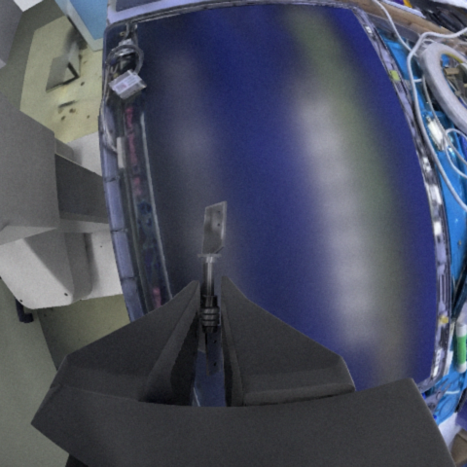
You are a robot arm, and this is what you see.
The sideways correction needed to align the end effector with the white tape roll @ (435,65) is 22 cm right.
To point straight at the white tape roll @ (435,65), the robot's hand shifts in its camera picture up.
